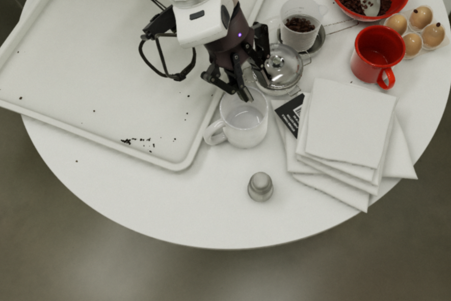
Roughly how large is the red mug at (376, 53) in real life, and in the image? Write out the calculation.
Physical span ≈ 11.2 cm
Edges: (367, 83), (386, 26)
Span in the image = √((386 - 367)² + (83 - 26)²) = 60 px
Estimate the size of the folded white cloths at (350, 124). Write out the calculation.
Physical span ≈ 13.4 cm
Edges: (308, 114), (386, 134)
Span in the image = √((386 - 308)² + (134 - 114)²) = 81 px
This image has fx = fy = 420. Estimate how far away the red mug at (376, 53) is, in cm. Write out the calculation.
Depth = focal length · physical span / span in the image = 420 · 11.2 / 60 = 78.4 cm
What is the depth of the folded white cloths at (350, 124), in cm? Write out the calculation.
Depth = focal length · physical span / span in the image = 420 · 13.4 / 81 = 69.5 cm
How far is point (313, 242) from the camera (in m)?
1.387
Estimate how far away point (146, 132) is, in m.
0.783
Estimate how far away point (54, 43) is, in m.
0.865
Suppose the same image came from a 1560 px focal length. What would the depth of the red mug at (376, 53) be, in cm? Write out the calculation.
Depth = focal length · physical span / span in the image = 1560 · 11.2 / 60 = 291.2 cm
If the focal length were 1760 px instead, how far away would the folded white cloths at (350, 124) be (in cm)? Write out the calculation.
Depth = focal length · physical span / span in the image = 1760 · 13.4 / 81 = 291.2 cm
